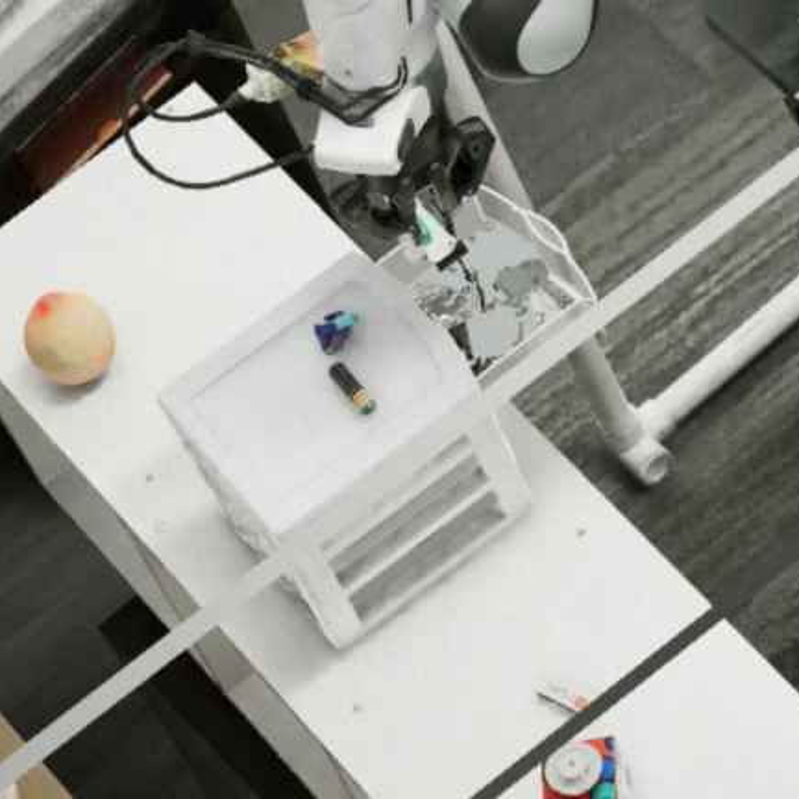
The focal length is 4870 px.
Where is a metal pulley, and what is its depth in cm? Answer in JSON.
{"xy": [565, 779], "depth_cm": 360.6}
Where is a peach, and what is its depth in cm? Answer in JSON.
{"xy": [76, 341], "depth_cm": 395.6}
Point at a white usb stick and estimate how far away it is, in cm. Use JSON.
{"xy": [563, 700], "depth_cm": 371.9}
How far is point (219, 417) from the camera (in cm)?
373.9
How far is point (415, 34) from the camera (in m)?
3.540
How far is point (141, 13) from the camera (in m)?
4.655
